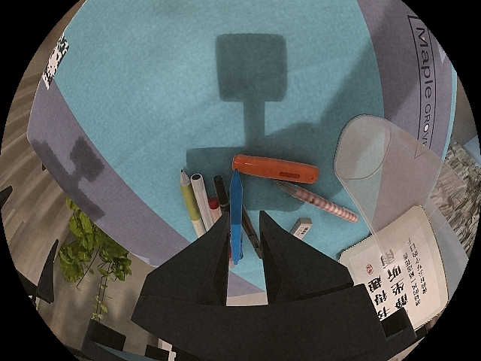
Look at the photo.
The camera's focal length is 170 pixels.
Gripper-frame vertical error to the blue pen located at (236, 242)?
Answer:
down 0.061 m
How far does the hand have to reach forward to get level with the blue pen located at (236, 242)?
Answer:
0.029 m
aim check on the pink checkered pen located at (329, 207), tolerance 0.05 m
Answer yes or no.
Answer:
no
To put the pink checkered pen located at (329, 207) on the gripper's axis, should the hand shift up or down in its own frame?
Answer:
down
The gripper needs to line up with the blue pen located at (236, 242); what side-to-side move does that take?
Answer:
left 0.007 m
